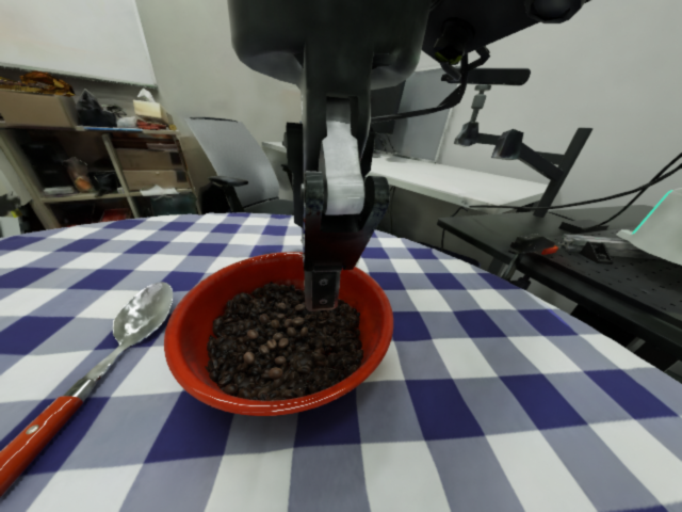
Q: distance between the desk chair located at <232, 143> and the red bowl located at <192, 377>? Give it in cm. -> 164.8cm.
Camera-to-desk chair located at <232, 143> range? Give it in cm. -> 143.6cm.
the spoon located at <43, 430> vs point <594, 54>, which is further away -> Point <594, 54>.
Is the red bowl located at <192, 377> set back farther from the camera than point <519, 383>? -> No.
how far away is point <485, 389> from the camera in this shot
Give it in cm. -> 18.6cm.
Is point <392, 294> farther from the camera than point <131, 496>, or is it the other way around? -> Point <392, 294>.
